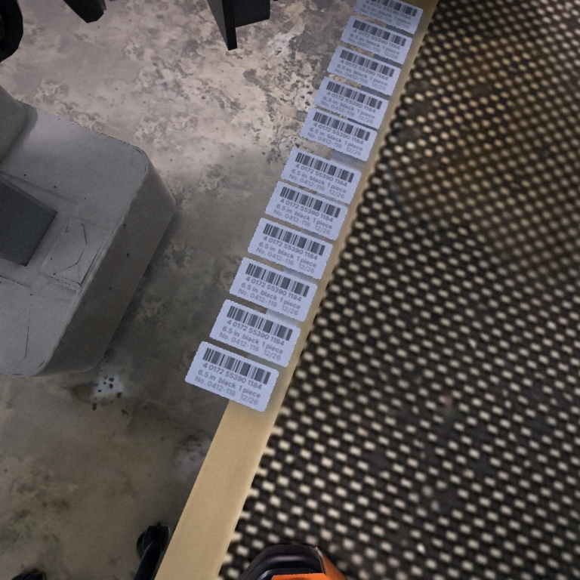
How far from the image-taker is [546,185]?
0.151 m

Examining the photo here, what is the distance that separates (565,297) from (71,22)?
1455 millimetres

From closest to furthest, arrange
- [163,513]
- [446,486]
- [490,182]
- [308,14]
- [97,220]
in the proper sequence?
[446,486], [490,182], [97,220], [163,513], [308,14]

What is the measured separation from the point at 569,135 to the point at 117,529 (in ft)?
3.394

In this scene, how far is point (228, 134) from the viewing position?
3.181 feet

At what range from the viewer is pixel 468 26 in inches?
6.54

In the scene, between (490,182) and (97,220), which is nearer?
(490,182)

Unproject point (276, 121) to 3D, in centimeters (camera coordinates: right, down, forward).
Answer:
(-4.3, -51.7, 98.7)

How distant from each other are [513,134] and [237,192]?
2.784 feet

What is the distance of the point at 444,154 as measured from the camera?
5.96 inches

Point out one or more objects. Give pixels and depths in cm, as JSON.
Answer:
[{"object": "white barcode label", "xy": [215, 367], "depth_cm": 12.6}, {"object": "barcode sticker", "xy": [342, 136], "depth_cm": 14.9}]

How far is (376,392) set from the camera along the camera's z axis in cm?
12.9

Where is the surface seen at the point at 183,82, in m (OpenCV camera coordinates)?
(-0.330, -0.639, 0.994)

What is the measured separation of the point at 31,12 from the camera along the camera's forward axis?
1.009m

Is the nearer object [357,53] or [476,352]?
[476,352]

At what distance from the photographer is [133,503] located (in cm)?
77.3

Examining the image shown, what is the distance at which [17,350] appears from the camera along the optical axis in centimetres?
58.5

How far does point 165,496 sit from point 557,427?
2.909ft
